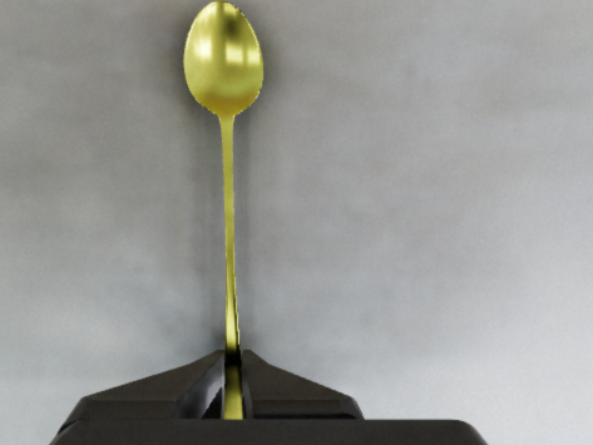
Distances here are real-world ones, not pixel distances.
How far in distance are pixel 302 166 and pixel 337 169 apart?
0.043 feet

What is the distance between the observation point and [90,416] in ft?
0.206

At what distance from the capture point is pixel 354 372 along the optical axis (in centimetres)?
15.6

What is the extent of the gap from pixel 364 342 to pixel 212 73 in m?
0.111

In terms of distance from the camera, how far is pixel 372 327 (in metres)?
0.156

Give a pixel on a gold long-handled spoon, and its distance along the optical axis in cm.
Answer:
(216, 41), 13.1 cm

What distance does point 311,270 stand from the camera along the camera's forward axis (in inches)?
5.95

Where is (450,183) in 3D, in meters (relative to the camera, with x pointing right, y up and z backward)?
(0.056, 0.014, -0.158)

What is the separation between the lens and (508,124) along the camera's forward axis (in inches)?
6.34

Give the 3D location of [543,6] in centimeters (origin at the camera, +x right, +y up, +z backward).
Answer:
(8.8, 7.8, -16.1)

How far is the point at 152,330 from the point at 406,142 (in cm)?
11.6

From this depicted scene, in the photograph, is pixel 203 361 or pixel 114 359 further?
pixel 114 359

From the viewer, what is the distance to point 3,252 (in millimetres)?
131

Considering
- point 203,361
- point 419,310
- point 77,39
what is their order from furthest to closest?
point 419,310
point 77,39
point 203,361

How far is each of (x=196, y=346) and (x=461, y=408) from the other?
10.6cm

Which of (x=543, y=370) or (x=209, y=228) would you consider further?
(x=543, y=370)

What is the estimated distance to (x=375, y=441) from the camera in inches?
2.53

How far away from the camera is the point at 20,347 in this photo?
13.4cm
